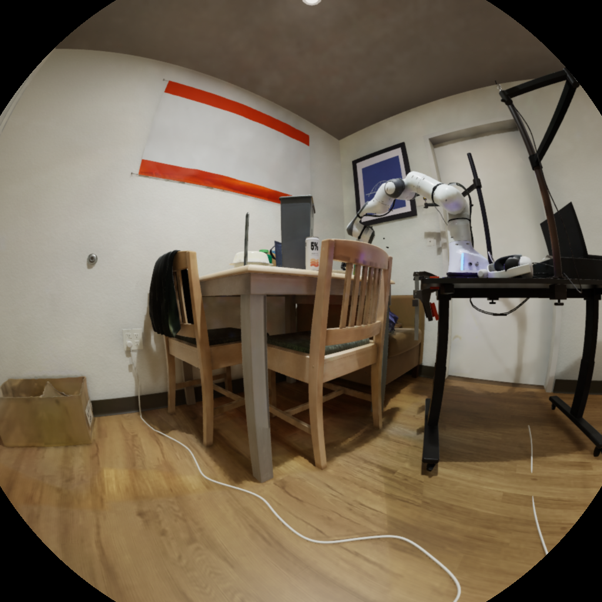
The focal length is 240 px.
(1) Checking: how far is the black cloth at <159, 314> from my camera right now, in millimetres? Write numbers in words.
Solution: nine hundred fifty-seven millimetres
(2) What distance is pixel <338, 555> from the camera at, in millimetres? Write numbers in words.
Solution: three hundred eighty-six millimetres
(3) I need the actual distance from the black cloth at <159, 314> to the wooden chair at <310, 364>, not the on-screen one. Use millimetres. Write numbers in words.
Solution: six hundred ninety-four millimetres
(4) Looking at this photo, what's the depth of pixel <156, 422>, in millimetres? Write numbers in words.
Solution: one thousand sixty-four millimetres
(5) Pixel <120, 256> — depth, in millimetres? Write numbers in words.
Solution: one thousand one hundred six millimetres
